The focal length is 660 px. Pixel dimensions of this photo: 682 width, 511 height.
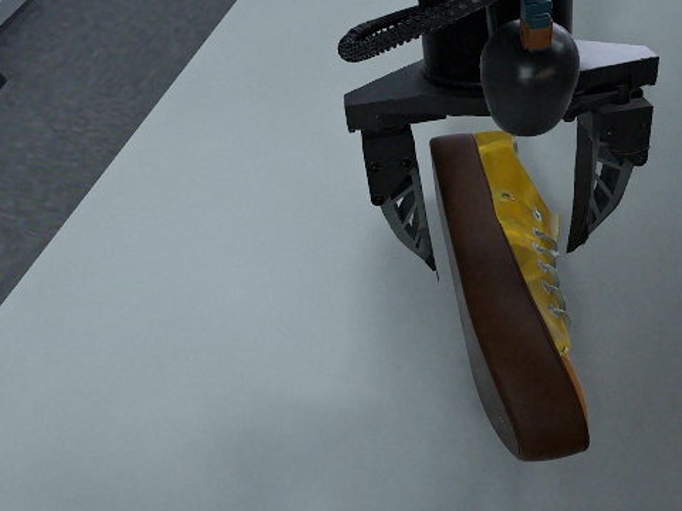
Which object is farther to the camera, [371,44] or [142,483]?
[142,483]

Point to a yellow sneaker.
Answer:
(510, 260)

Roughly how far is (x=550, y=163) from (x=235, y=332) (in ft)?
0.863

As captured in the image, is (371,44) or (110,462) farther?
(110,462)

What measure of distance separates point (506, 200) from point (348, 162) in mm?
168

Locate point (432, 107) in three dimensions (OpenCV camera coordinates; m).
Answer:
(0.042, -0.068, 0.300)

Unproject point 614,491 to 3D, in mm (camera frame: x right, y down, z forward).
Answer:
(149, 129, 354)

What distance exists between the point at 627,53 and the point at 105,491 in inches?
15.13

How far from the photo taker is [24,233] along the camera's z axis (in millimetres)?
1641

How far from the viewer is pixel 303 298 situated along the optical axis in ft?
1.525

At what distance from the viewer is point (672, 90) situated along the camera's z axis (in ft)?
1.670

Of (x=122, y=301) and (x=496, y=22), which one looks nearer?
(x=496, y=22)

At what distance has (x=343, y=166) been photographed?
52.9 centimetres

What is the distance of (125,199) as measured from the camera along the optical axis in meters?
0.555

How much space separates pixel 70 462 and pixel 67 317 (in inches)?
4.47

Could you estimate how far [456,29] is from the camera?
0.909 ft

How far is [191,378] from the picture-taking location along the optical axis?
17.55 inches

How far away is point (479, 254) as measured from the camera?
358mm
